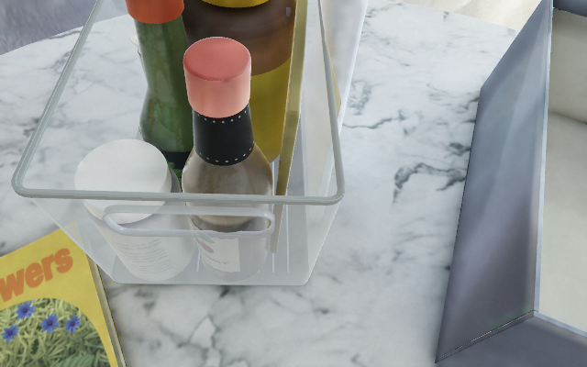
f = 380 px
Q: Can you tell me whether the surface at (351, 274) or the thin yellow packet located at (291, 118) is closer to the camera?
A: the thin yellow packet located at (291, 118)
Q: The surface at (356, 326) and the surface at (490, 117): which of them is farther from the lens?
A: the surface at (490, 117)
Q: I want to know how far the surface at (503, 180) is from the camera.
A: ~10.2 inches
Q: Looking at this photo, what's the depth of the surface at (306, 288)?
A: ~11.0 inches
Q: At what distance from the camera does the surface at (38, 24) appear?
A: ~26.6 inches
